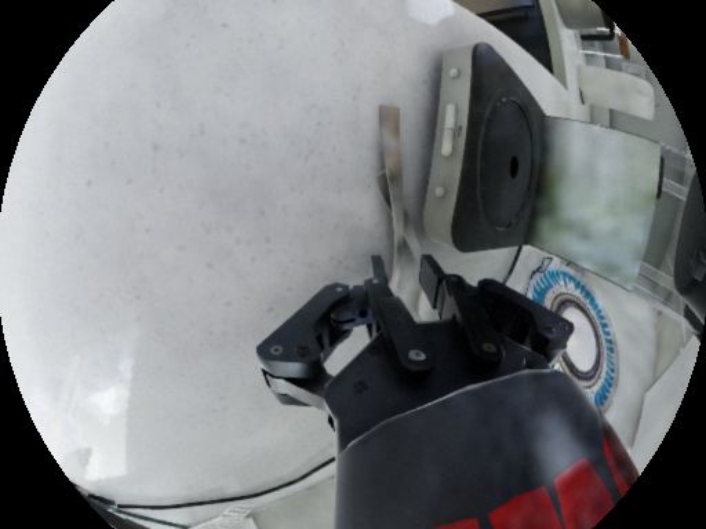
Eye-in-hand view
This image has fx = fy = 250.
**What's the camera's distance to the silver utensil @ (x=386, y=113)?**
That's 5.2 in.

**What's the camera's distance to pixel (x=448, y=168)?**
That's 5.9 in.

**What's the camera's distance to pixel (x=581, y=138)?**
That's 6.3 in.

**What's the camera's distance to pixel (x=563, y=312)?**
That's 17.1 in.

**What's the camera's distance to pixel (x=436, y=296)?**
That's 5.3 in.

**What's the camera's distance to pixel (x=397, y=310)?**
That's 3.6 in.

